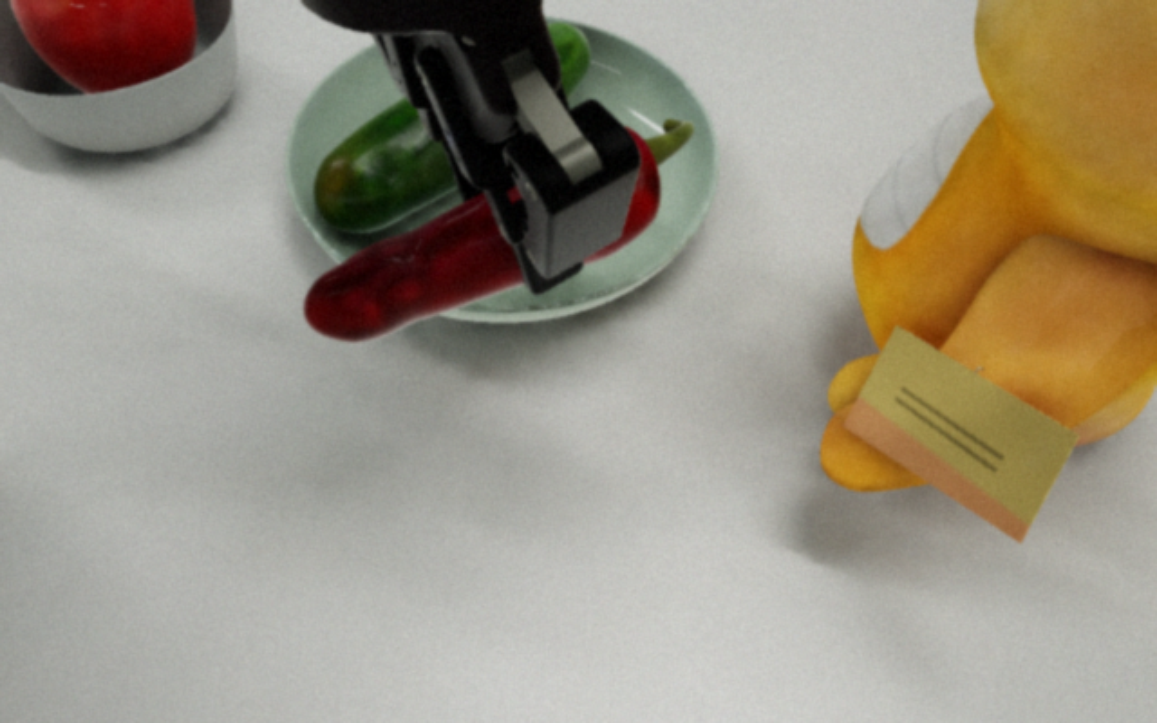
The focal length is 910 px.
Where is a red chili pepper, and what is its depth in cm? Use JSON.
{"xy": [393, 297], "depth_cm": 30.4}
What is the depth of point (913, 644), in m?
0.320
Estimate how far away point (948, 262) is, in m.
0.301
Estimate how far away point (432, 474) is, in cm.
35.2
